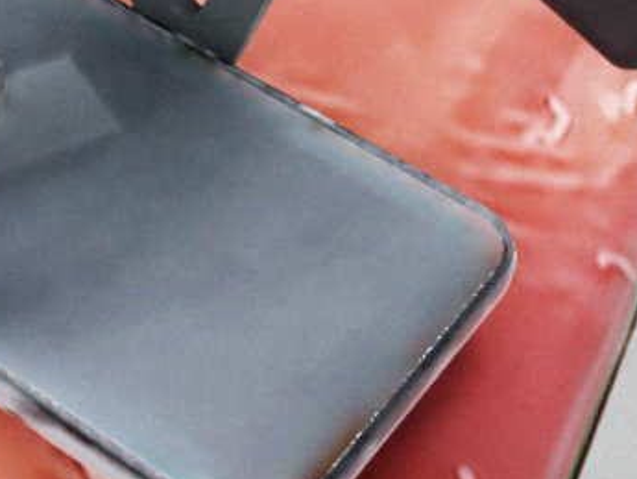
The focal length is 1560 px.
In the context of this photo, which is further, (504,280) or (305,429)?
(504,280)

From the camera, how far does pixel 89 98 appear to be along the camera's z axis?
10.85 inches

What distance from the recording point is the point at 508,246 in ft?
0.87

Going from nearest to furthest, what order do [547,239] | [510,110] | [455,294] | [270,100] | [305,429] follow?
[305,429]
[455,294]
[270,100]
[547,239]
[510,110]

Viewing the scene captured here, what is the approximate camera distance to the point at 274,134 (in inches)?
10.87

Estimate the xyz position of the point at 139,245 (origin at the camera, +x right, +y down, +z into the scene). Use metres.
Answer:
(-0.029, 0.001, 0.255)

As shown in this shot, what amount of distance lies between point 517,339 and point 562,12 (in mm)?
129

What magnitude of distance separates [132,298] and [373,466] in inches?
2.02

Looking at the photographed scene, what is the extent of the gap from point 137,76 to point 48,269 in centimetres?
4.8

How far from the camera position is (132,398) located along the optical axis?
234 mm

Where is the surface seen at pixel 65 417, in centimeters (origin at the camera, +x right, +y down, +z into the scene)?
(-3.8, 2.6, 23.0)

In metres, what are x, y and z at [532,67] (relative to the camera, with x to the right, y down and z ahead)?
(0.046, -0.037, 0.339)

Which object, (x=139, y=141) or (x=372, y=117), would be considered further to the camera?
(x=372, y=117)

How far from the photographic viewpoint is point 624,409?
3.664 ft

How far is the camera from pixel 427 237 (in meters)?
0.27

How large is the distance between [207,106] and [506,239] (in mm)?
58

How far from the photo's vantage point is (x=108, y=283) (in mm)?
248

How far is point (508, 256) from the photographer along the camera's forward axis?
26.4cm

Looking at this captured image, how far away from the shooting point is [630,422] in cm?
111.0

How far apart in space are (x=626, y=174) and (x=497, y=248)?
0.07 m

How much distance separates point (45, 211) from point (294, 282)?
0.04 m

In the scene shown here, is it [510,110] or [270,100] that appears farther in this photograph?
[510,110]

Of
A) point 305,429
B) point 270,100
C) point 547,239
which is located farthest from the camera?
point 547,239
